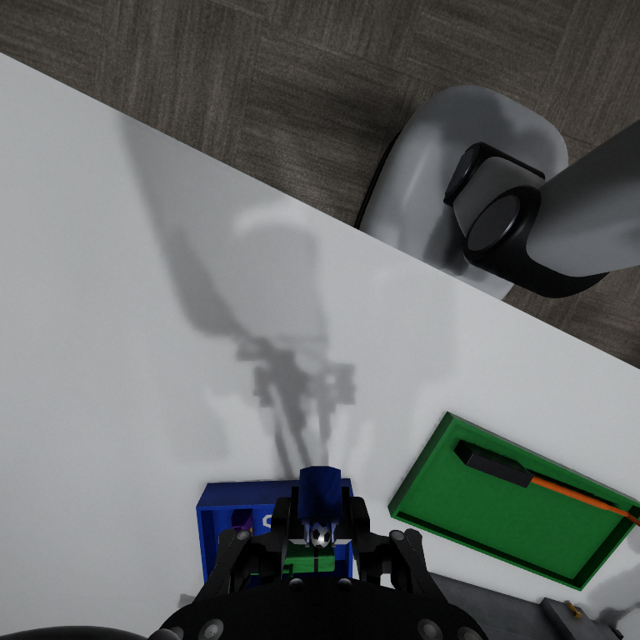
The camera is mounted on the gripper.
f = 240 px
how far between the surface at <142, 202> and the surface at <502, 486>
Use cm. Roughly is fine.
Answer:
44
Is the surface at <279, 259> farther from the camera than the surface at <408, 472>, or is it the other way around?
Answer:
surface at <408, 472>
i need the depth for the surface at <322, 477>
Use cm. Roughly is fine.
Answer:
9
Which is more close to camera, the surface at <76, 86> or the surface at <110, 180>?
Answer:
surface at <110, 180>
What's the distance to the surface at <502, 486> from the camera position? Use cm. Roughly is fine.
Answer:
25
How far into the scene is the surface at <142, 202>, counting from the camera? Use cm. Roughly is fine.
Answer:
19
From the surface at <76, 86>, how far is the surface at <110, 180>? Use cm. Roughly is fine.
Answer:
113
